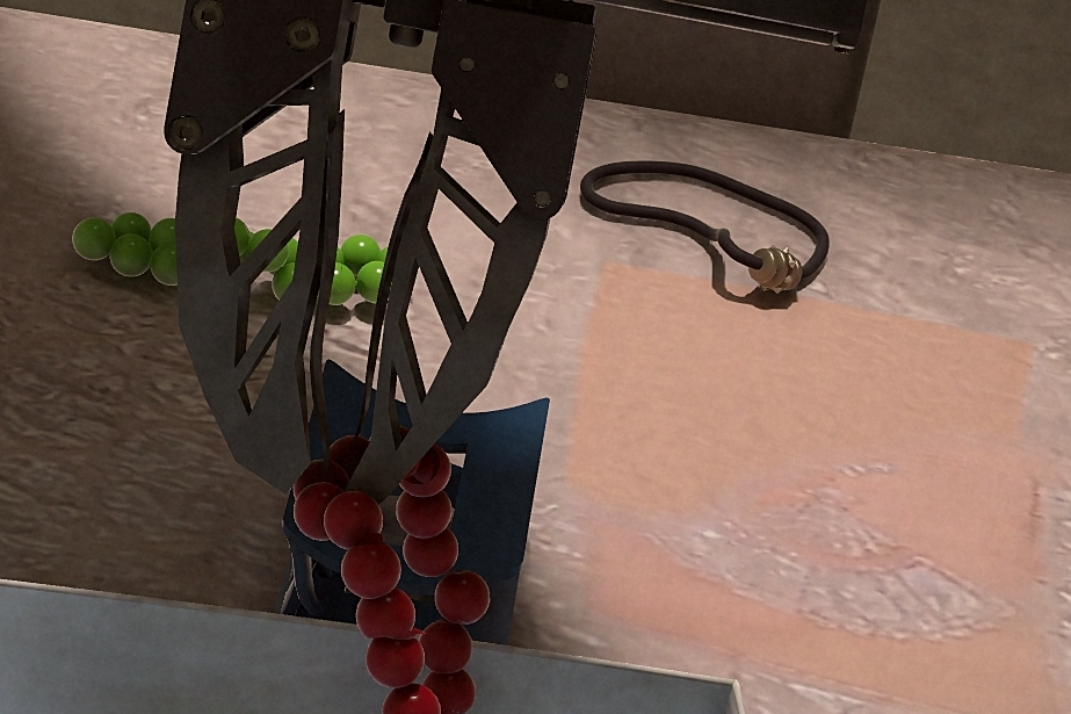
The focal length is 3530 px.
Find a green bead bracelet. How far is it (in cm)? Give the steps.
Pixel: (136, 254)
Edges: (122, 275), (131, 212)
Apparent size = √((131 − 122)² + (275 − 212)²) = 64 px
Real size ≈ 1.5 cm
Depth = focal length × real size / apparent size = 3530 × 1.5 / 64 = 82.7 cm
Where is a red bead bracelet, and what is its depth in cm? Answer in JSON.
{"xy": [388, 615], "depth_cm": 57.4}
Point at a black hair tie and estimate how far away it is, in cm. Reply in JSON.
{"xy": [783, 267], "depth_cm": 85.1}
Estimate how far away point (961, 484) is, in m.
0.801
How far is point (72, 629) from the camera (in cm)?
66.1
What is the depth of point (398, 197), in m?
0.875
